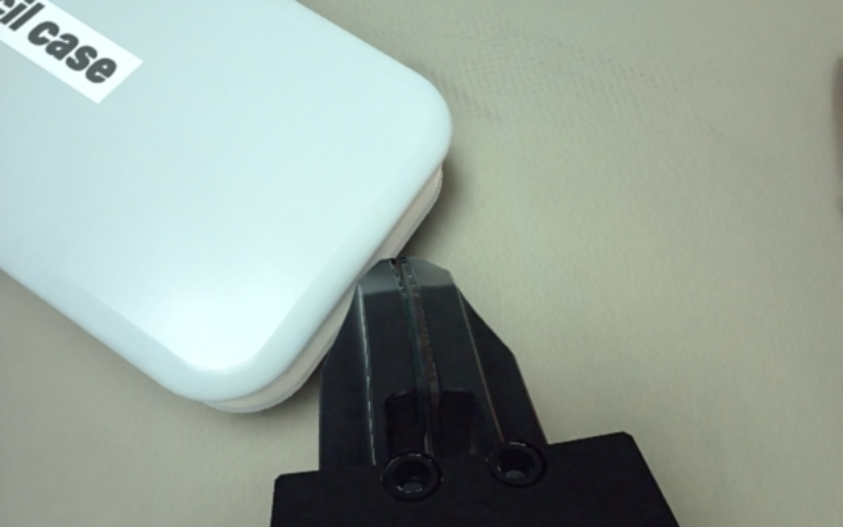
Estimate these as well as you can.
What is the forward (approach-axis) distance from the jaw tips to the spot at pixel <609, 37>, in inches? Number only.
2.7
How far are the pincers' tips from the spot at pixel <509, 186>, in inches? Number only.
1.8
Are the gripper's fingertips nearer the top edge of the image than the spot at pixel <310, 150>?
no
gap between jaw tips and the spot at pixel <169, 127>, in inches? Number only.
2.3
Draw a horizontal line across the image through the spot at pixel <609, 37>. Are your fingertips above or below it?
below
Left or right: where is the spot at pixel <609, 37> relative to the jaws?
right
